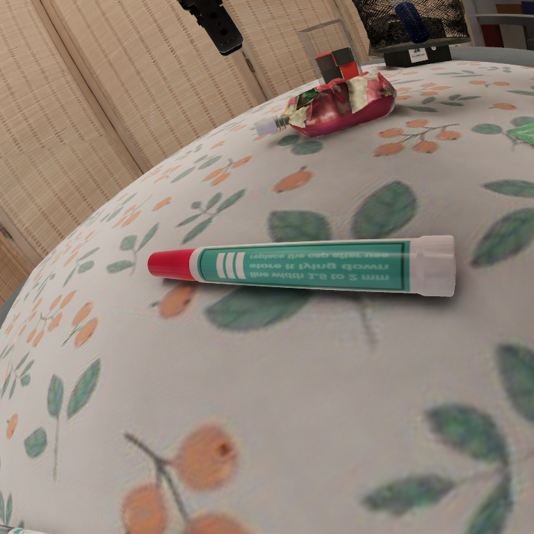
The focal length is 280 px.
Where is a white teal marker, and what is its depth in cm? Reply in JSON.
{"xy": [336, 259], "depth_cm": 8.0}
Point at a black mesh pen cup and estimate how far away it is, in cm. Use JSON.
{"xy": [371, 36], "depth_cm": 14.4}
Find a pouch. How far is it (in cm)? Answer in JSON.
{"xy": [350, 98], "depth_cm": 18.8}
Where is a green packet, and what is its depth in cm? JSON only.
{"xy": [525, 130], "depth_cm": 10.2}
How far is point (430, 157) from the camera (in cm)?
12.4
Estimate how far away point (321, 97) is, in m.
0.193
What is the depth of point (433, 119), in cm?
15.8
